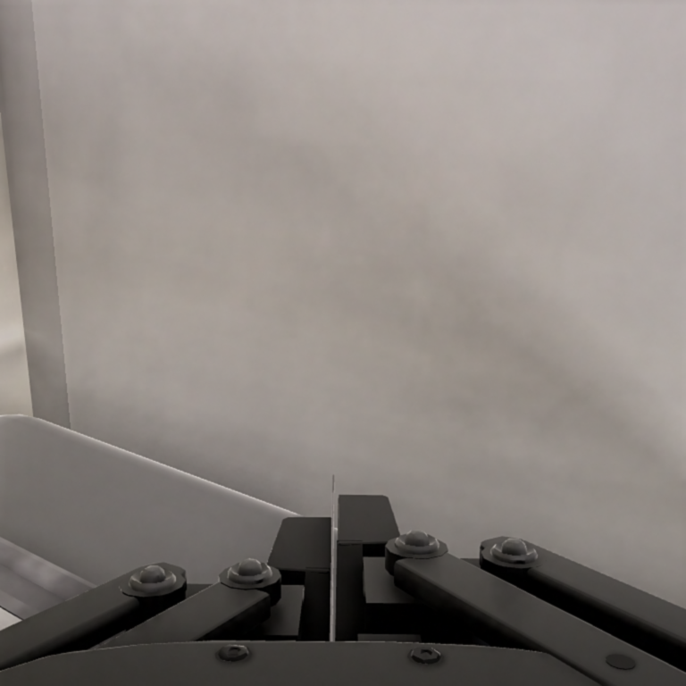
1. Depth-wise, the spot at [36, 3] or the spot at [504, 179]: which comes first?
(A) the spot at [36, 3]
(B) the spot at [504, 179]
(B)
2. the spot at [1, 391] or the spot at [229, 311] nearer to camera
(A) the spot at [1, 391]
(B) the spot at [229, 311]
(B)
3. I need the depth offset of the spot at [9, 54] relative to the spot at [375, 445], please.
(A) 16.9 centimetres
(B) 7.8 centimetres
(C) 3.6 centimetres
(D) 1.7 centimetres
(C)
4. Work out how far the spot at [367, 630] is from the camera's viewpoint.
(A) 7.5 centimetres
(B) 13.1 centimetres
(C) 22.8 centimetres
(A)
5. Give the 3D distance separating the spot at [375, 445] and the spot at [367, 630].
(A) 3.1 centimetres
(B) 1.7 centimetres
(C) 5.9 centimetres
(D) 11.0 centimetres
(D)
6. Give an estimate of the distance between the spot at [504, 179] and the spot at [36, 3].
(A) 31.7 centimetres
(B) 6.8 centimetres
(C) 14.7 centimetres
(C)
